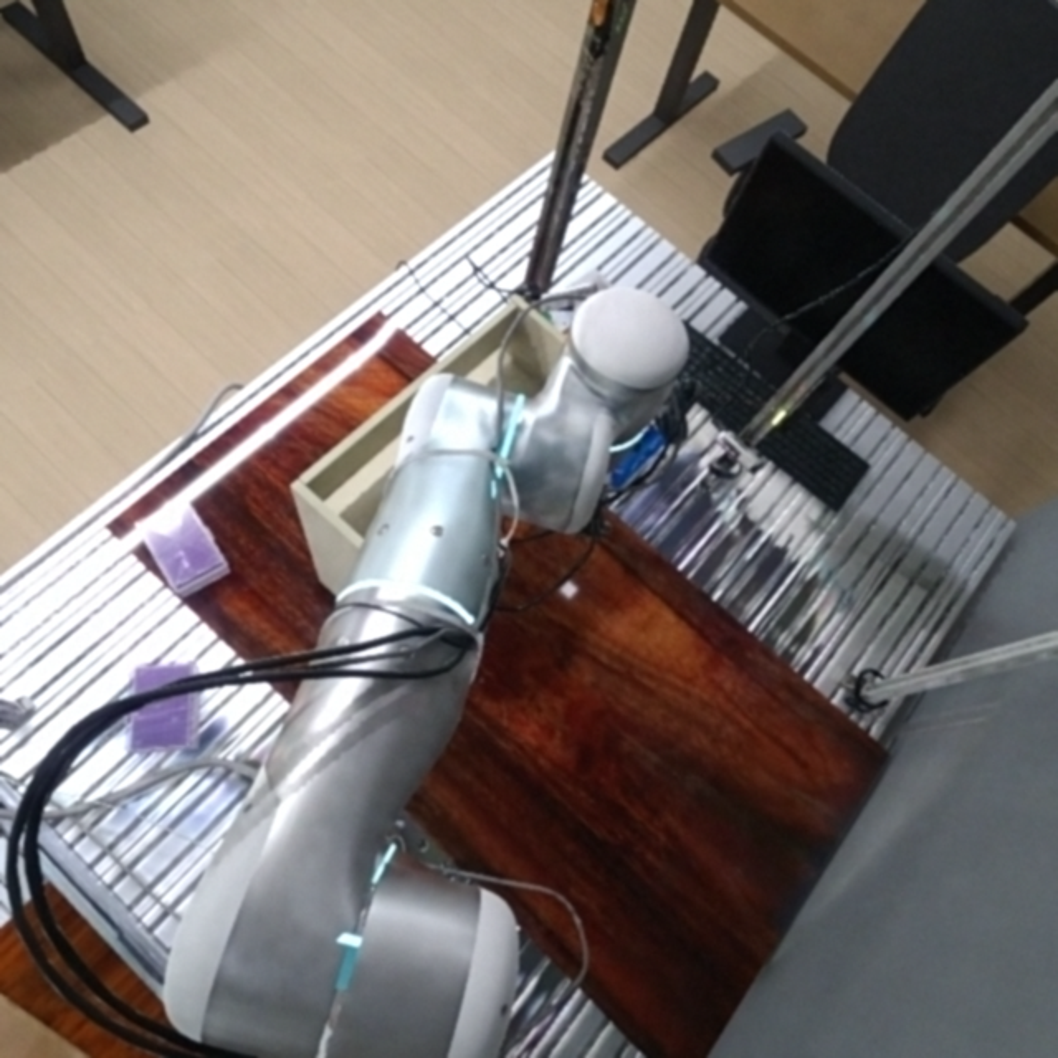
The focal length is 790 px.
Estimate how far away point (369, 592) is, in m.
0.494
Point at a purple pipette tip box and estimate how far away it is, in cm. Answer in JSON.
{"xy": [169, 541], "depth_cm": 120.9}
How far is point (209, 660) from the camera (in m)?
1.216
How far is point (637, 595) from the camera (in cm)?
136.3
